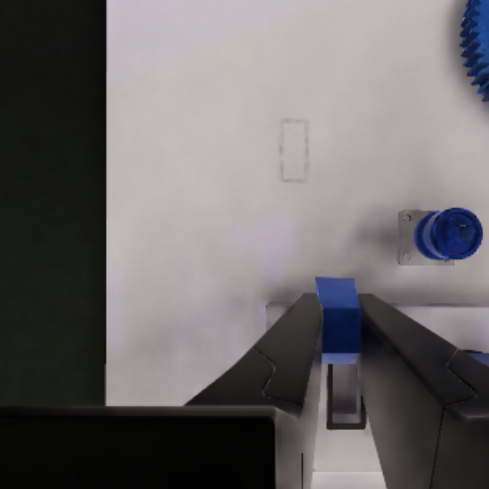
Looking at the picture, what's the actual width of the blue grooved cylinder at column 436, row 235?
1.3 cm

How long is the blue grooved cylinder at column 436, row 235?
1.9 cm

